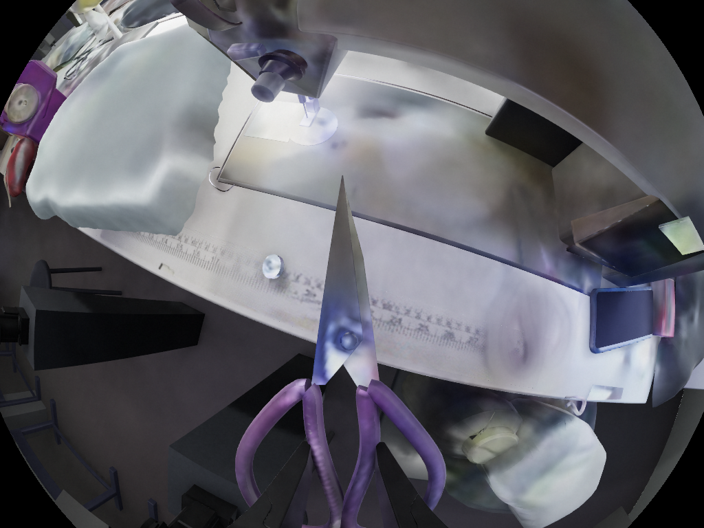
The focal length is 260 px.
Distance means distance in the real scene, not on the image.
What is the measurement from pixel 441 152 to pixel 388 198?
0.079 metres

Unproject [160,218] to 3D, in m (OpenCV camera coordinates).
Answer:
(-0.181, -0.043, 0.201)

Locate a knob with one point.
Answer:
[270,86]

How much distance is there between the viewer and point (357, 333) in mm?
107

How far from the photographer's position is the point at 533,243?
22.5cm

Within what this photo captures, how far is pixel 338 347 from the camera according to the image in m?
0.106

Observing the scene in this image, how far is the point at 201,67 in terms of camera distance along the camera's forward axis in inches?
8.78

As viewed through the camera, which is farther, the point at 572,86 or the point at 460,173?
the point at 460,173

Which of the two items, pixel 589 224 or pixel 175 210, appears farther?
pixel 175 210

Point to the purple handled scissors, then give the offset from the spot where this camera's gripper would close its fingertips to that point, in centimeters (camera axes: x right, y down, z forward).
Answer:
(342, 302), offset (0.2, -6.9, 0.8)

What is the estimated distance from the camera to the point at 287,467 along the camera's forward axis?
0.262ft

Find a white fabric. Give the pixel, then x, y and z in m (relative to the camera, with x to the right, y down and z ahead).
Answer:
(155, 142), at (-0.205, -0.127, 0.201)

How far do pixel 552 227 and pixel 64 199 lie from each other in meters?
0.617

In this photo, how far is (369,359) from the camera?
107mm

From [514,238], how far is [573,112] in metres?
0.163

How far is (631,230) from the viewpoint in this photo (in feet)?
0.408

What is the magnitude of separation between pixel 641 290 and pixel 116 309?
1077 mm

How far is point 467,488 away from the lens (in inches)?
10.09

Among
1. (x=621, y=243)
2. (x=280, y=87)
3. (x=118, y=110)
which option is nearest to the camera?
(x=280, y=87)

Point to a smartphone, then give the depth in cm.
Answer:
(608, 313), 19.9 cm

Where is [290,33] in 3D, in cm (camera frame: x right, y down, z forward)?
(-3.2, -12.1, 9.8)
